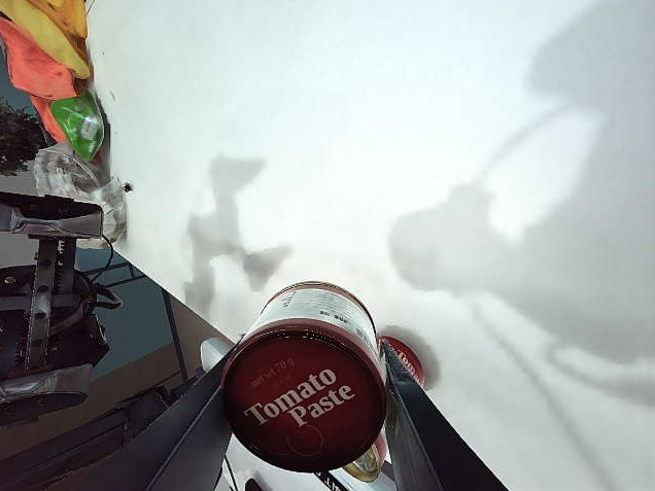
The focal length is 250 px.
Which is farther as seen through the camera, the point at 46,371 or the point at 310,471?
the point at 46,371

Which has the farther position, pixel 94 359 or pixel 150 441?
pixel 94 359

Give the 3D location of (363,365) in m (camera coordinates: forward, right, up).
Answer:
(0.072, 0.010, -0.035)

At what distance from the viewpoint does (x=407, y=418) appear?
0.220ft

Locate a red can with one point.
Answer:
[318,361]

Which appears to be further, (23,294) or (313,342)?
(23,294)

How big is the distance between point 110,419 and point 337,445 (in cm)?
50.4

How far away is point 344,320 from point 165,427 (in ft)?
0.18

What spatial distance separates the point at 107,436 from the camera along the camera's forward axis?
367 millimetres

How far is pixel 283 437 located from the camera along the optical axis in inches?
3.12

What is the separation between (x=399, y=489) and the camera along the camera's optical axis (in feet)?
0.25

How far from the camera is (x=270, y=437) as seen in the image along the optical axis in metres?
0.08

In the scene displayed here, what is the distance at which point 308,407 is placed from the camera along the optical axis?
0.251 feet

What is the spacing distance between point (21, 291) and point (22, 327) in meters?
0.03

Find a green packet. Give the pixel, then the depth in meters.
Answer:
[88, 141], 0.544 meters

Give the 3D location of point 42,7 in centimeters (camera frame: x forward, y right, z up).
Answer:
(46.7, -53.8, 45.0)

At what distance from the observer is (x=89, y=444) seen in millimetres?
352

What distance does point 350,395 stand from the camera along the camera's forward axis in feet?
0.24

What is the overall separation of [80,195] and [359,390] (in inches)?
31.02
